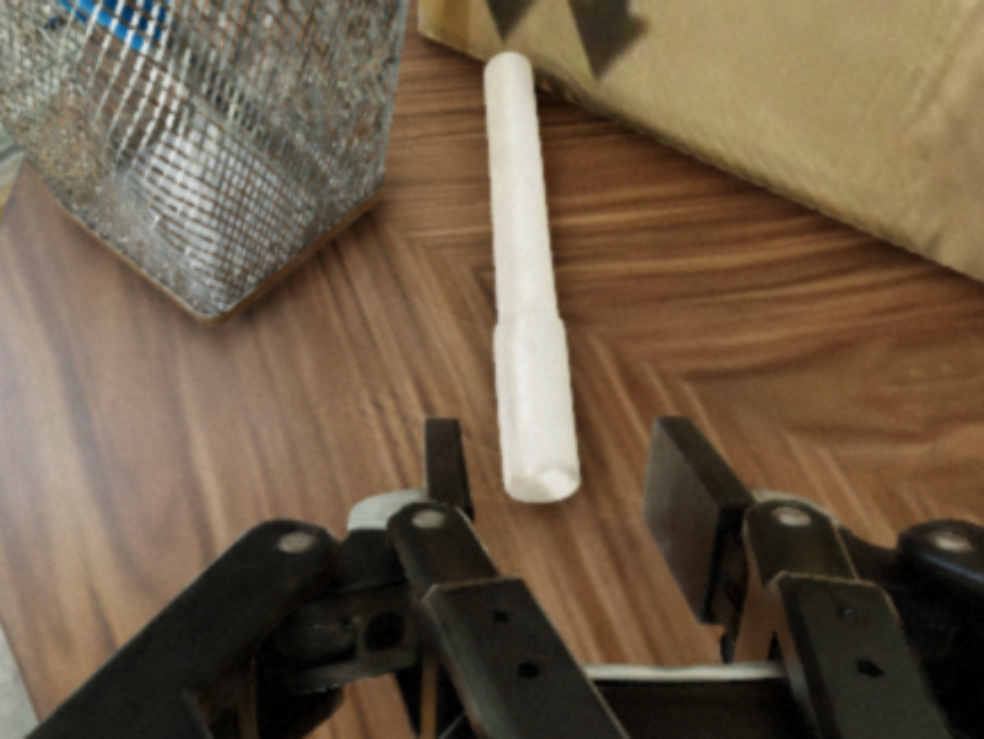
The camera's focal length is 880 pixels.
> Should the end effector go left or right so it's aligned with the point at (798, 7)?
right
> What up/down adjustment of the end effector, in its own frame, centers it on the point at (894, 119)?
up by 5.8 cm
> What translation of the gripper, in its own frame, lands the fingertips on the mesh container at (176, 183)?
left by 7.6 cm, up by 4.8 cm, forward by 3.2 cm
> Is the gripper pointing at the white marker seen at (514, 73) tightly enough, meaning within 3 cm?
no
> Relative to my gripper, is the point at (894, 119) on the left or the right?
right
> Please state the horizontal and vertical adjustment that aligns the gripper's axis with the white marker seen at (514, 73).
right by 0.4 cm, up by 6.7 cm
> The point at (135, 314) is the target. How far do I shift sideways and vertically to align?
left by 10.2 cm, up by 0.8 cm
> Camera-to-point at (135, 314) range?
about 23.8 cm
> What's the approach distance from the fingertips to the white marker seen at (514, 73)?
about 13.0 cm
